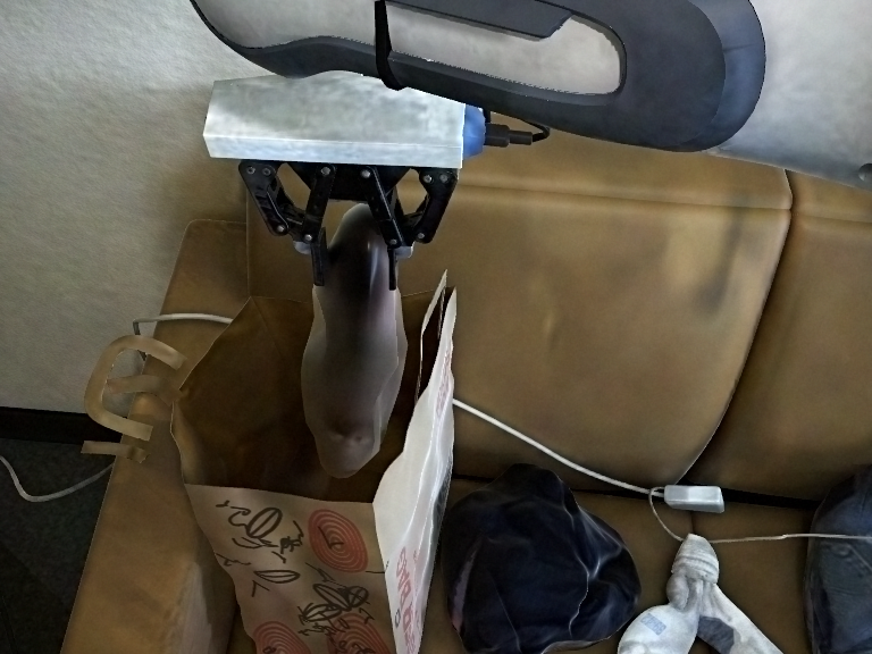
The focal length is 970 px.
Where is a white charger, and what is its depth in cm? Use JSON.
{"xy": [693, 494], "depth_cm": 129.2}
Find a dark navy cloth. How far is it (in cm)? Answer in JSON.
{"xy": [495, 568], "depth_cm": 106.5}
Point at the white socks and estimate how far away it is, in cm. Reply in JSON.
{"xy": [695, 561], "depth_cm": 121.5}
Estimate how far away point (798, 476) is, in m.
1.263
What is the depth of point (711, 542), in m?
1.247
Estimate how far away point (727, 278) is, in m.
1.078
